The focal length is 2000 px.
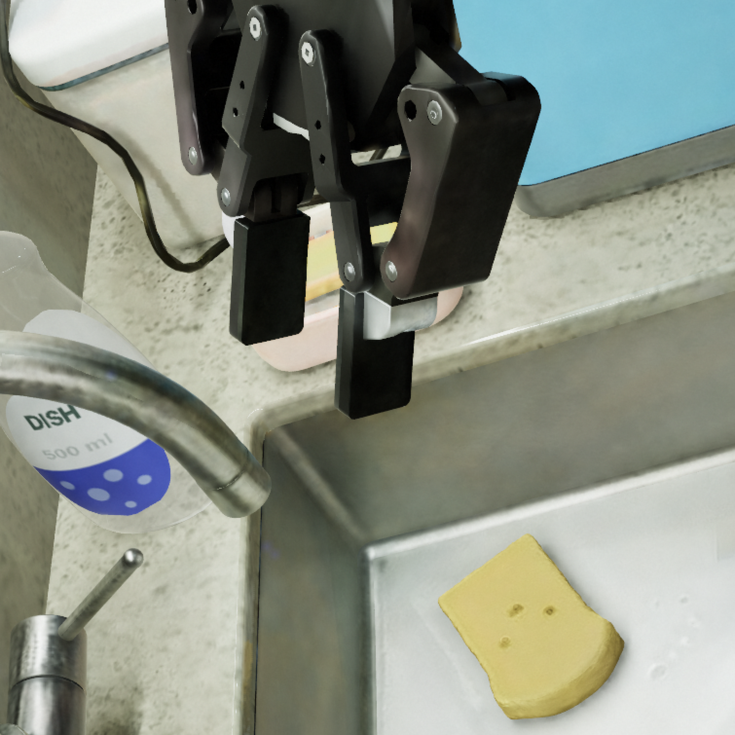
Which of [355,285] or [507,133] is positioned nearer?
[507,133]

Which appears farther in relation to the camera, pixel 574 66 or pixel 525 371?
pixel 525 371

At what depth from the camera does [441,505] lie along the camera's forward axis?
3.951 feet

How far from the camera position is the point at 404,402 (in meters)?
0.553

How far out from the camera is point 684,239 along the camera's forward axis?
1.074 m

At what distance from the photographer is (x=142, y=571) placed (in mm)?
1092

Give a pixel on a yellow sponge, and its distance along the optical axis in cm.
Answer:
[544, 624], 112.5 cm

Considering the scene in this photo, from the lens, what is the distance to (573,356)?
1.104m

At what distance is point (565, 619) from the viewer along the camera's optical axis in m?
1.122

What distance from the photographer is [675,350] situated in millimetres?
1101

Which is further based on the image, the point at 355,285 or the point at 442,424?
the point at 442,424

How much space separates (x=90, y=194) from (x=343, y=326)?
0.807 metres

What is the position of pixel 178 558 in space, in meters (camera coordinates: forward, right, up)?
(1.087, -0.103, -0.104)

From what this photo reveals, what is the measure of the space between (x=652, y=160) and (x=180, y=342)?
0.304 metres

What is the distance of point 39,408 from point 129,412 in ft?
0.998

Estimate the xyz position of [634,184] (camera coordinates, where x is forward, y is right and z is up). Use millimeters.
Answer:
(1104, 147, 101)

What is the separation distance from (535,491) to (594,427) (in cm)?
6.6

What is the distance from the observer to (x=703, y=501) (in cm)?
115.7
